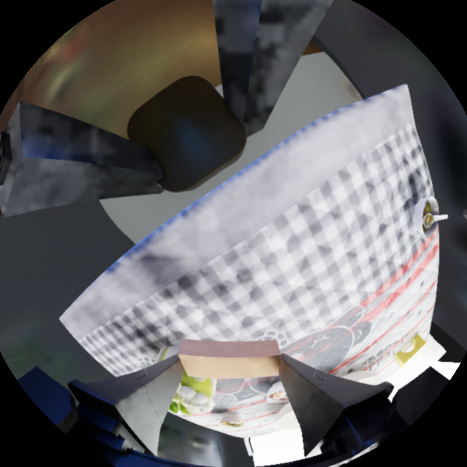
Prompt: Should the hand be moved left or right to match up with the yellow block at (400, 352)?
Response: Right

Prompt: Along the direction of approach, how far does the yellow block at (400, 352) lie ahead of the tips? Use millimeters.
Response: ~62 millimeters

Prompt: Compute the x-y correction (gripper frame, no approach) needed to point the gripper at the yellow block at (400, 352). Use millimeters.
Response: 295 millimeters right / 126 millimeters down

